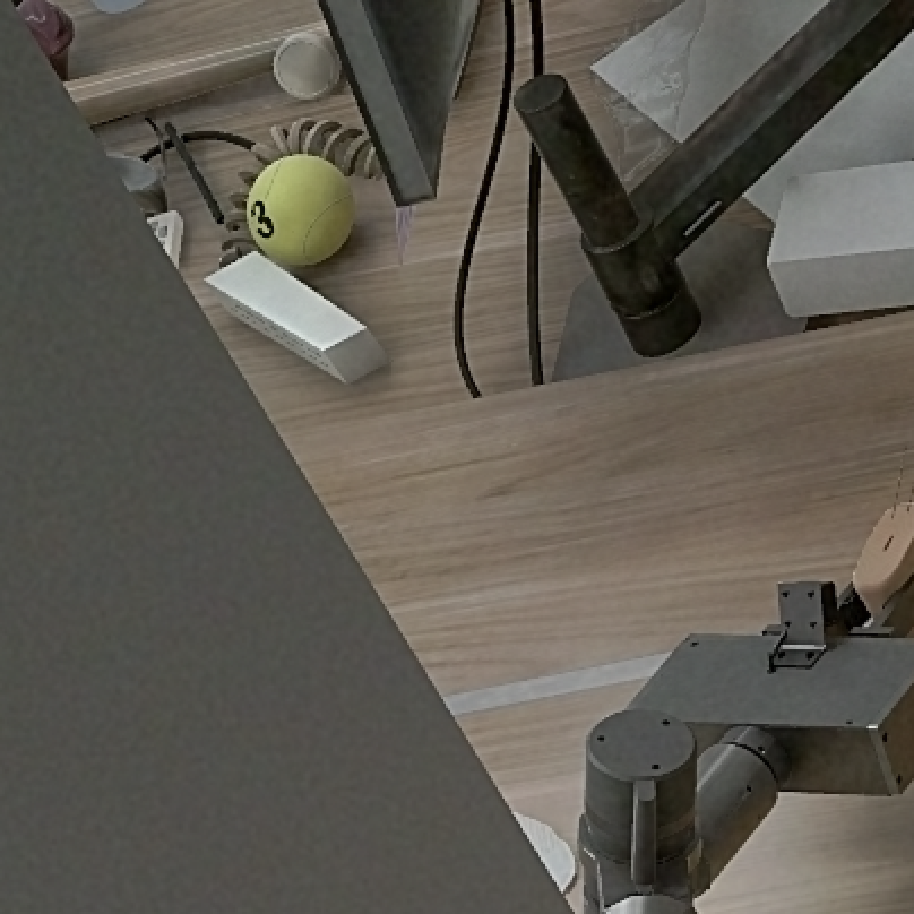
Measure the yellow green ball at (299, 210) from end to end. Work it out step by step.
Real span ≈ 6.7 cm
Opposite edges: (262, 248), (339, 172)
Span in pixels = √((339 − 262)² + (248 − 172)²) = 108 px
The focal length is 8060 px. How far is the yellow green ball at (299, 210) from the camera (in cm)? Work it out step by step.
Depth = focal length × real span ÷ span in pixels = 8060 × 6.7 ÷ 108 = 500.0 cm
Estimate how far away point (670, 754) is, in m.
4.08
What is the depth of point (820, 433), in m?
4.60
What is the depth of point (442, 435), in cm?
474.6
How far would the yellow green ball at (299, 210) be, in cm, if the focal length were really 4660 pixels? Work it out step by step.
Depth = focal length × real span ÷ span in pixels = 4660 × 6.7 ÷ 108 = 289.1 cm
